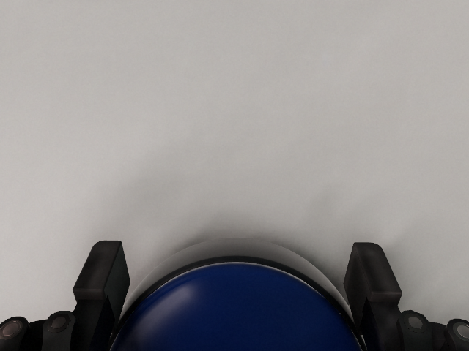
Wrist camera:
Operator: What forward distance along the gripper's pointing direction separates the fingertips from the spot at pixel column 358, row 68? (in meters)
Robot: 0.070 meters
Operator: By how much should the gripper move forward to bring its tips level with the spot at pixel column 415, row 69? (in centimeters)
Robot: 7.0 centimeters
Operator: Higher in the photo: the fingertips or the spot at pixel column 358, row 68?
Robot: The spot at pixel column 358, row 68
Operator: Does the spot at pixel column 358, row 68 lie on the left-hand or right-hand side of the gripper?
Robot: Right
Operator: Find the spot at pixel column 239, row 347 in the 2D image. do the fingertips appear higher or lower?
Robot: Higher
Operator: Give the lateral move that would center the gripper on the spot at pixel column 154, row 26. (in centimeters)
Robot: 3.3 centimeters left
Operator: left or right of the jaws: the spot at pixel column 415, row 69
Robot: Right
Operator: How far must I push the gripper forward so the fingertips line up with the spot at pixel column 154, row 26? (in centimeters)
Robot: 8.3 centimeters
